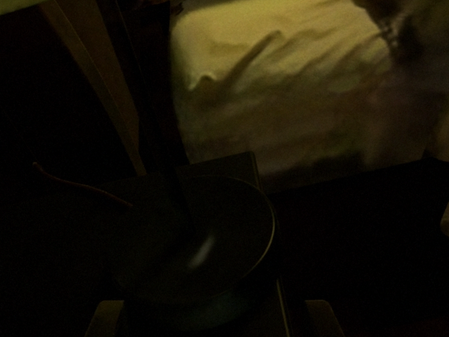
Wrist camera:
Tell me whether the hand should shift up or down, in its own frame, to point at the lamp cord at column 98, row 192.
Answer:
In the tool frame, the vertical direction toward the lamp cord at column 98, row 192 is down.
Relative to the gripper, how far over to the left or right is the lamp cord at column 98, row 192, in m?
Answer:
The horizontal offset in the image from the tool tip to the lamp cord at column 98, row 192 is 0.094 meters left.
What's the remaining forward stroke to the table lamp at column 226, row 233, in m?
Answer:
The gripper's remaining advance to be level with the table lamp at column 226, row 233 is 0.216 meters.
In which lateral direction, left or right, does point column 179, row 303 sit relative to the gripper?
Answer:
Horizontally, point column 179, row 303 is offset from the gripper to the left.
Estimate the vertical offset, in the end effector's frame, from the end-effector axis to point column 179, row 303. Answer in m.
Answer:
The TCP, moving up or down in the end effector's frame to center on point column 179, row 303, needs to go 0.078 meters down.
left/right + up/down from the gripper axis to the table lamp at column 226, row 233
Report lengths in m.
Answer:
Aligning the claw with the table lamp at column 226, row 233 in the tool frame takes 0.009 meters right and 0.049 meters down.
